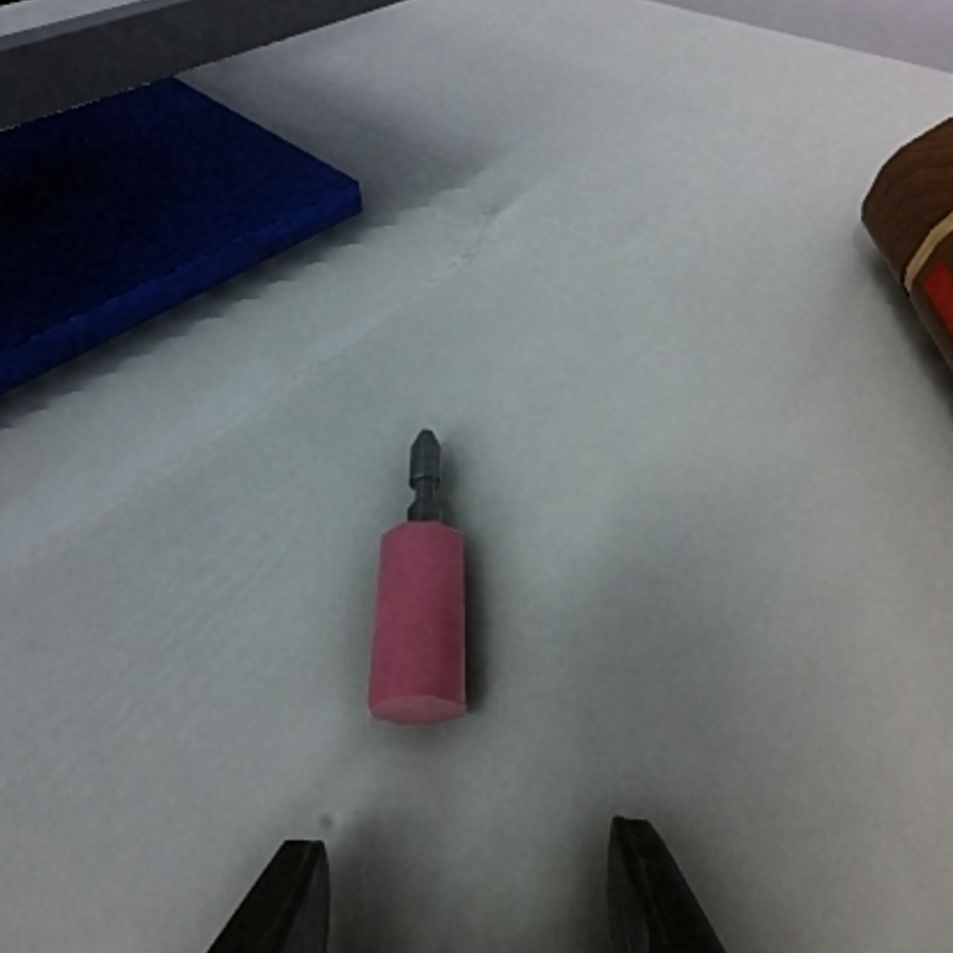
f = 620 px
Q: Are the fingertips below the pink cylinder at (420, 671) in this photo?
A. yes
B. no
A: A
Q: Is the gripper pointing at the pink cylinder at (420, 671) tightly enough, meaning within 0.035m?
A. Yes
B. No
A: A
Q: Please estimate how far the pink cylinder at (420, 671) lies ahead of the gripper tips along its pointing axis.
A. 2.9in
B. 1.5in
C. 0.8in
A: C
